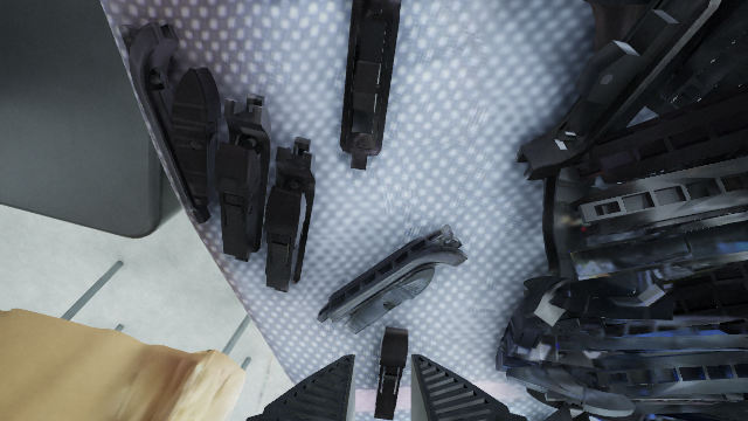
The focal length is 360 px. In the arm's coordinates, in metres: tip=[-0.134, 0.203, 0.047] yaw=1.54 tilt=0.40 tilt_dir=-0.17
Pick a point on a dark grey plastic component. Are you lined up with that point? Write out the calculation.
Dark grey plastic component: at (416, 281)
Going straight down, the gripper lands at: (386, 313)
Error right in the image ~ 0.013 m
Error up in the image ~ 0.032 m
Image right, in the arm's axes = (cos(yaw), sin(yaw)) = (cos(1.54), sin(1.54)) = (0.031, 1.000)
Image up, in the arm's axes = (-sin(yaw), cos(yaw)) = (-1.000, 0.031)
Move = error right * image right + error up * image up = 0.013 * (0.031, 1.000) + 0.032 * (-1.000, 0.031) = (-0.032, 0.014) m
New position = tip + move = (-0.134, 0.203) + (-0.032, 0.014) = (-0.166, 0.217) m
Length of the move = sqrt((-0.032)**2 + 0.014**2) = 0.035 m
Lined up (within 0.02 m)? 0.035 >= 0.02, so no
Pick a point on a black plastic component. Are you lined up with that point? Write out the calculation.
Black plastic component: at (393, 367)
Going straight down, the gripper lands at: (386, 313)
Error right in the image ~ 0.004 m
Error up in the image ~ -0.025 m
Image right, in the arm's axes = (cos(yaw), sin(yaw)) = (cos(1.54), sin(1.54)) = (0.031, 1.000)
Image up, in the arm's axes = (-sin(yaw), cos(yaw)) = (-1.000, 0.031)
Move = error right * image right + error up * image up = 0.004 * (0.031, 1.000) + (-0.025) * (-1.000, 0.031) = (0.025, 0.003) m
New position = tip + move = (-0.134, 0.203) + (0.025, 0.003) = (-0.109, 0.206) m
Length of the move = sqrt(0.025**2 + 0.003**2) = 0.025 m
Lined up (within 0.02 m)? 0.025 >= 0.02, so no
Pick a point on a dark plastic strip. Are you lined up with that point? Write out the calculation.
Dark plastic strip: at (431, 246)
Going straight down, the gripper lands at: (386, 313)
Error right in the image ~ 0.020 m
Error up in the image ~ 0.049 m
Image right, in the arm's axes = (cos(yaw), sin(yaw)) = (cos(1.54), sin(1.54)) = (0.031, 1.000)
Image up, in the arm's axes = (-sin(yaw), cos(yaw)) = (-1.000, 0.031)
Move = error right * image right + error up * image up = 0.020 * (0.031, 1.000) + 0.049 * (-1.000, 0.031) = (-0.048, 0.022) m
New position = tip + move = (-0.134, 0.203) + (-0.048, 0.022) = (-0.182, 0.225) m
Length of the move = sqrt((-0.048)**2 + 0.022**2) = 0.053 m
Lined up (within 0.02 m)? 0.053 >= 0.02, so no
